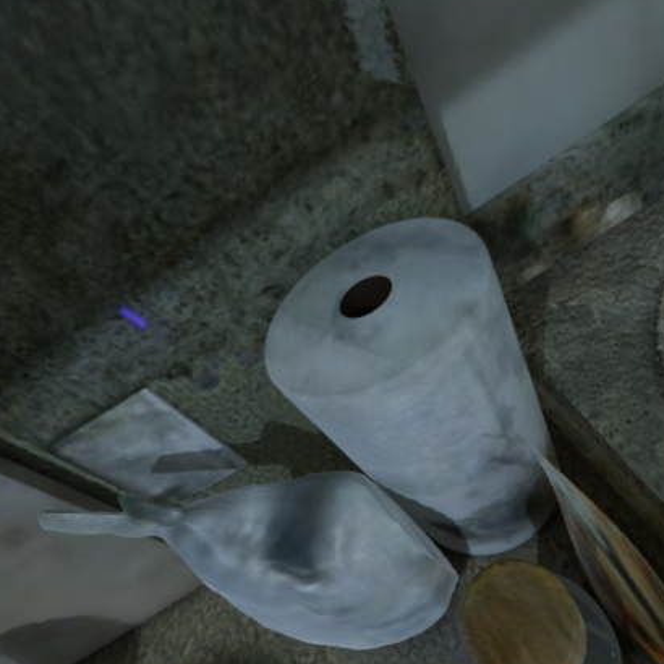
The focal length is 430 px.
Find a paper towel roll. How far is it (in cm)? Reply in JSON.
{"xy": [404, 314], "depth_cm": 25.8}
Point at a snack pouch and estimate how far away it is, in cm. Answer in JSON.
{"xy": [595, 546], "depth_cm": 25.0}
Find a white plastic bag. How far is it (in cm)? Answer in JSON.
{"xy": [300, 536], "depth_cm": 31.7}
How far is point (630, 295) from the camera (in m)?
0.389
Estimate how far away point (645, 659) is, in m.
0.329
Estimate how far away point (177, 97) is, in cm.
27.0
